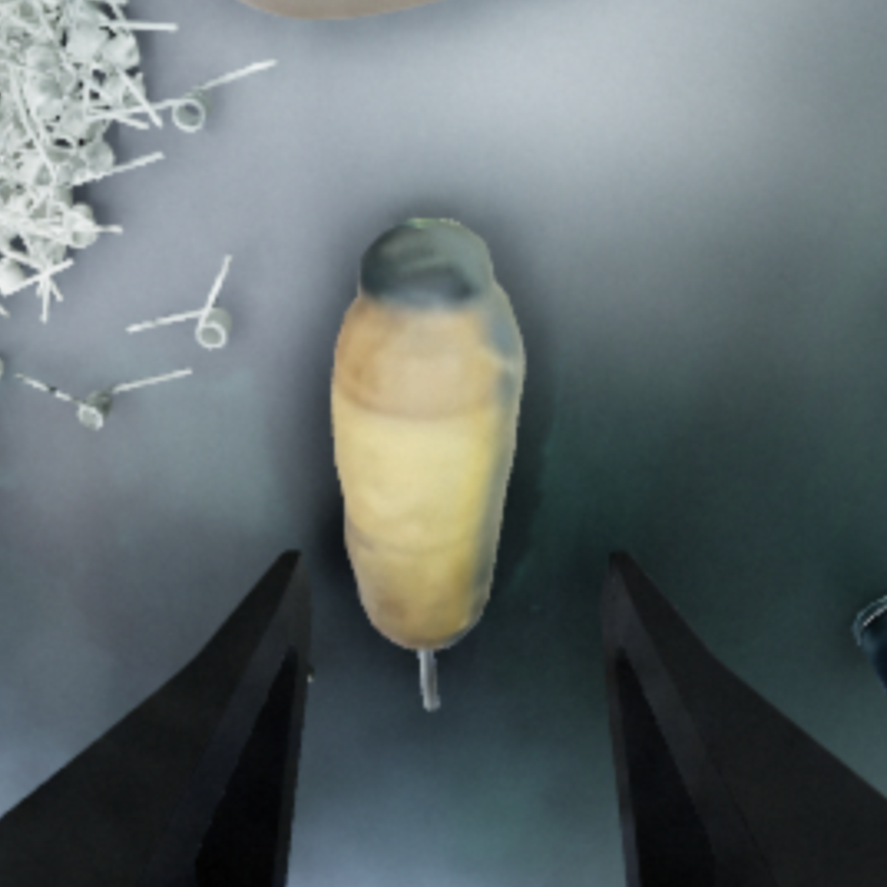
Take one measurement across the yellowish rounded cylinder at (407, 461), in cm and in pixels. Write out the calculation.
Actual span ≈ 2.4 cm
Endpoints: (334, 453), (509, 473)
Apparent span = √((509 − 334)² + (473 − 453)²) = 176 px
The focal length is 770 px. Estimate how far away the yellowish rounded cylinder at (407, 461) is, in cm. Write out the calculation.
Depth = focal length × actual span ÷ apparent span = 770 × 2.4 ÷ 176 = 10.5 cm
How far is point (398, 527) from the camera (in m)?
0.100
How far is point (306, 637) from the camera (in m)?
0.119
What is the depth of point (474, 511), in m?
0.101
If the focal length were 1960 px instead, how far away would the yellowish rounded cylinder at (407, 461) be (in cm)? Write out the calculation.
Depth = focal length × actual span ÷ apparent span = 1960 × 2.4 ÷ 176 = 26.7 cm
